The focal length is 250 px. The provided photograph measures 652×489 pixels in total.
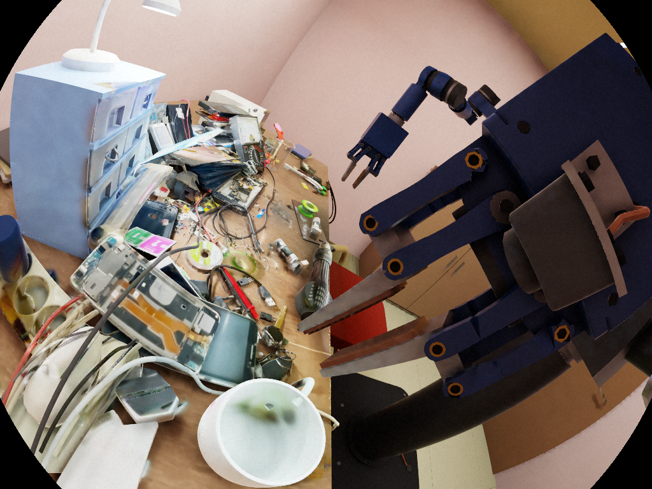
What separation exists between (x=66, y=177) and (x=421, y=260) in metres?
0.29

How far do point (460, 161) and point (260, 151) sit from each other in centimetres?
64.2

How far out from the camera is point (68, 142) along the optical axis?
4.70 inches

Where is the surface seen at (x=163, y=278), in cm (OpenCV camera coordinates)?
(-16.8, 3.5, 21.9)

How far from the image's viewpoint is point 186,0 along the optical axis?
0.38 m

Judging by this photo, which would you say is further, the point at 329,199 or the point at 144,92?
the point at 329,199

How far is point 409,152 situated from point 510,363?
198.6cm

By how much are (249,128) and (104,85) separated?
0.49 metres

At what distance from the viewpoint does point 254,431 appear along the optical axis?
0.627ft

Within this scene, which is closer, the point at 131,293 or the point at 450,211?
the point at 131,293

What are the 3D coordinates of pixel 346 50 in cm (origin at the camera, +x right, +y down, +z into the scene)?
(15.2, -142.3, 143.1)

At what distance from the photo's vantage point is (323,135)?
179.1cm

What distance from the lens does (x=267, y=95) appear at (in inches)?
64.87

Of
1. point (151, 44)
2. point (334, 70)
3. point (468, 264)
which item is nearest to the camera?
point (151, 44)

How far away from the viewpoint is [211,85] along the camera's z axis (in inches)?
34.97

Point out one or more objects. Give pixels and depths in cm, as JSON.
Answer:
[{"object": "white cable", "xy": [99, 388], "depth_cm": 9.8}, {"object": "white wick spool", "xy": [216, 260], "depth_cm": 32.8}, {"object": "mug", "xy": [260, 449], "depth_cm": 17.7}, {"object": "black rectangular panel", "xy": [179, 118], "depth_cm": 43.8}]

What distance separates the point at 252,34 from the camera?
848 mm

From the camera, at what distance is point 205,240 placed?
1.123ft
